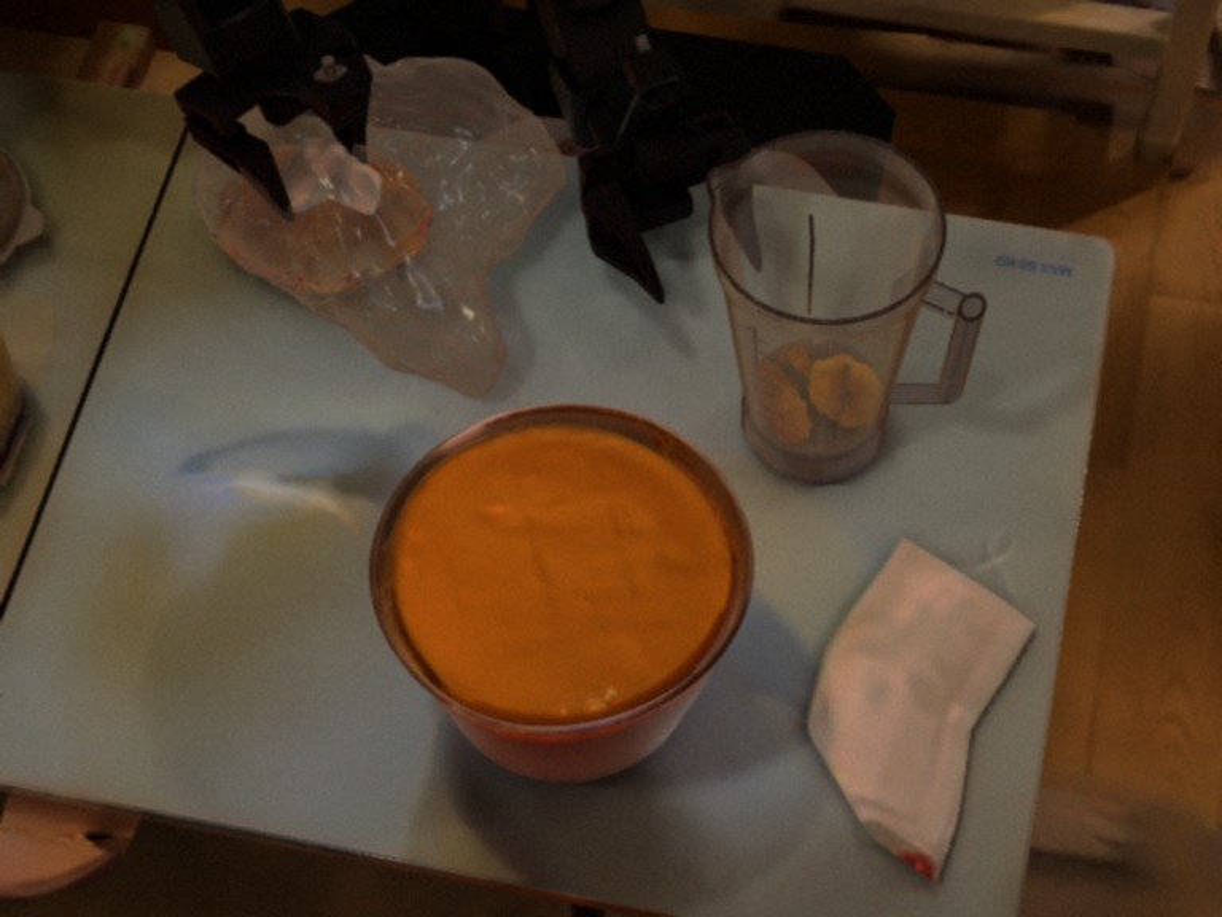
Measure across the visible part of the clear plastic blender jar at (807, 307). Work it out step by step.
Actual span ≈ 12.4 cm
Opposite edges: (728, 322), (943, 284)
Apparent span = sqrt((943 - 728)^2 + (322 - 284)^2) = 218 px
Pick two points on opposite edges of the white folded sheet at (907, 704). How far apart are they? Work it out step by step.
Actual span ≈ 9.6 cm
Opposite edges: (817, 670), (970, 729)
Apparent span = sqrt((970 - 817)^2 + (729 - 670)^2) = 164 px
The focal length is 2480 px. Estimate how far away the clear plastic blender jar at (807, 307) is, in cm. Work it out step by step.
Distance = focal length * actual span / apparent span = 2480 * 12.4 / 218 = 141.1 cm
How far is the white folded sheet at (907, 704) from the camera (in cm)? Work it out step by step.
Distance = focal length * actual span / apparent span = 2480 * 9.6 / 164 = 145.2 cm
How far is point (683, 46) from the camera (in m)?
2.494
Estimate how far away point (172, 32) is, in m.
1.501
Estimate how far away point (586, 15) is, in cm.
161.5
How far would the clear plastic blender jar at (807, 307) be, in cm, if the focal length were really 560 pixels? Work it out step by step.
Distance = focal length * actual span / apparent span = 560 * 12.4 / 218 = 31.9 cm
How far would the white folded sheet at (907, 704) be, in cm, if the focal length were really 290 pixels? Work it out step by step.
Distance = focal length * actual span / apparent span = 290 * 9.6 / 164 = 17.0 cm
